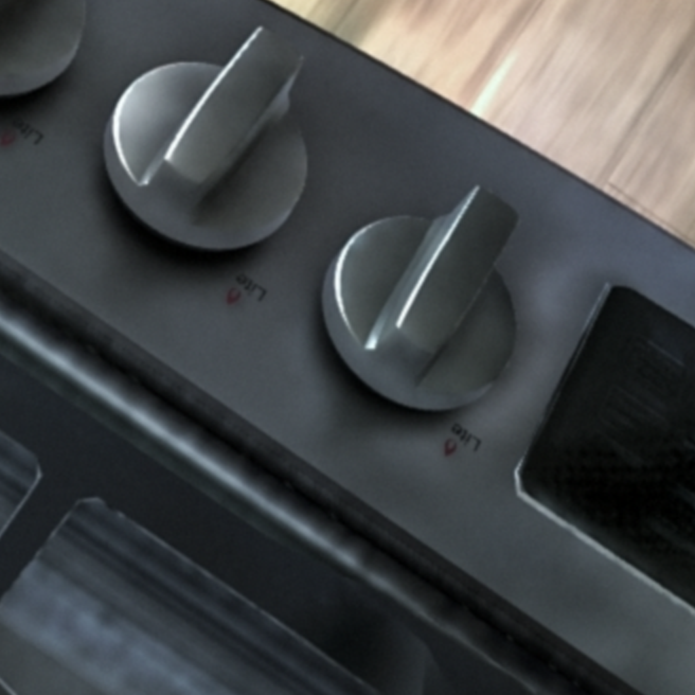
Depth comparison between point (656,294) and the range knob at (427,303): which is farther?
point (656,294)
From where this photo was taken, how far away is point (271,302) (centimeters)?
~42.3 centimeters
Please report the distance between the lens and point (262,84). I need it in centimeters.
~40.5 centimeters
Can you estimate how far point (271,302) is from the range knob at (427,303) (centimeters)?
~4.6 centimeters
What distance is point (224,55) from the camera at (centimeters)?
~45.4 centimeters
